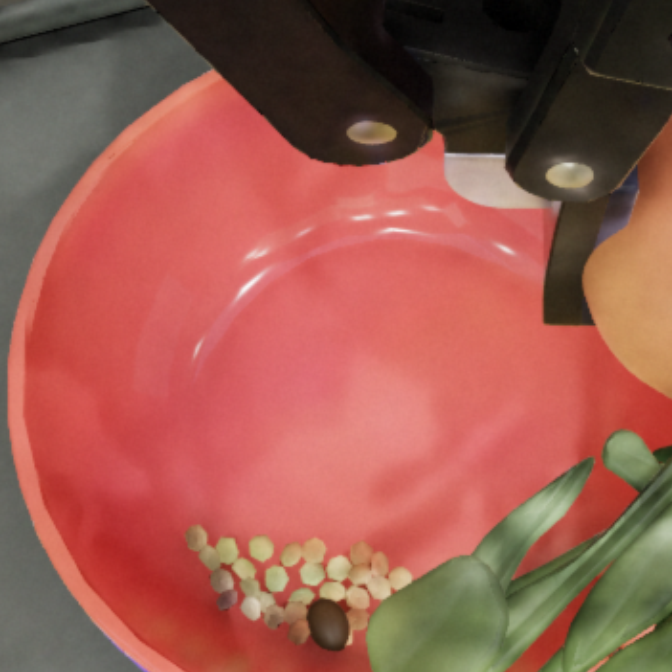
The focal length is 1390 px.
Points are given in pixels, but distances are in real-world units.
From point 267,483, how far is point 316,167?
6.9 centimetres

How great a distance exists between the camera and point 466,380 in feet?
0.990

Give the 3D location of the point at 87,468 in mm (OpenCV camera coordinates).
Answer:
(-48, 25, 277)

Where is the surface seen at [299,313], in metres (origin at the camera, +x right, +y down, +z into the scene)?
(-0.008, -0.005, 0.310)

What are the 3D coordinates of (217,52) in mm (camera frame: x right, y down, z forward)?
(-10, -23, 111)

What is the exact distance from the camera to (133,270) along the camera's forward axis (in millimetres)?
294

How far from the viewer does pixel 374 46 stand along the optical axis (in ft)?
0.370

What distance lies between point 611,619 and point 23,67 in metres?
0.256

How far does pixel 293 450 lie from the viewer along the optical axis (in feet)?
0.980

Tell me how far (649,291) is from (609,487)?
155mm

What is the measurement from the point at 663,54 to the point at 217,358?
8.51 inches

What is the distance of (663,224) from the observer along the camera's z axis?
0.138 meters

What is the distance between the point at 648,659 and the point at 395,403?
17.3 cm

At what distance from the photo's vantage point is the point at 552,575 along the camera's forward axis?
0.134 meters

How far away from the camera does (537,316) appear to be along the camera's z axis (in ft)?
1.008

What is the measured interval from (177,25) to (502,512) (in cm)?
19.9

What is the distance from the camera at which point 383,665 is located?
5.17 inches

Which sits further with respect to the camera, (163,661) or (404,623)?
(163,661)

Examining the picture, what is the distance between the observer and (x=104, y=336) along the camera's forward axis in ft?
0.951
